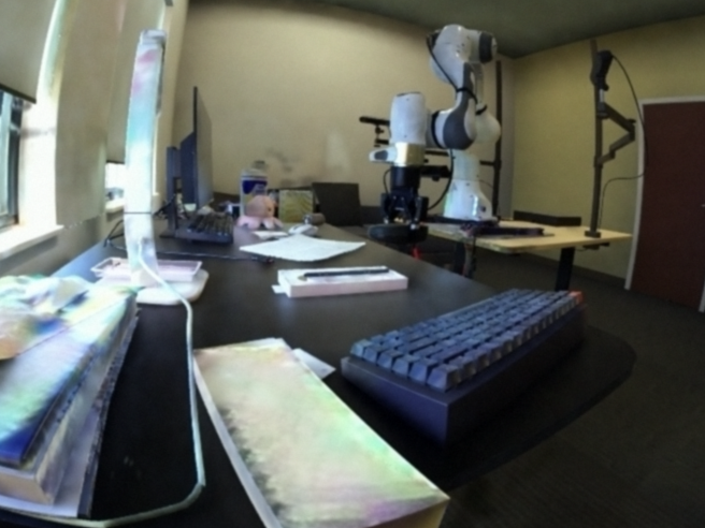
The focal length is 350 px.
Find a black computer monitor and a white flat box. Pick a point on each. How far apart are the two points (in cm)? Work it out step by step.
Black computer monitor: pixel (187, 159), depth ≈ 81.5 cm
White flat box: pixel (376, 283), depth ≈ 56.5 cm
Difference in the image plane ≈ 50.8 cm
Depth difference = 81.5 - 56.5 = 25.0 cm
Straight-line distance = sqrt(difference in the image plane^2 + depth difference^2) = sqrt(50.8^2 + 25.0^2) = 56.6 cm
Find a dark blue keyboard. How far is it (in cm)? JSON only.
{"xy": [478, 351], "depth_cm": 25.1}
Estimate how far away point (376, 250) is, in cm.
92.4
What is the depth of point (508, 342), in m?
0.265
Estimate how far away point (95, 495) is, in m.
0.126
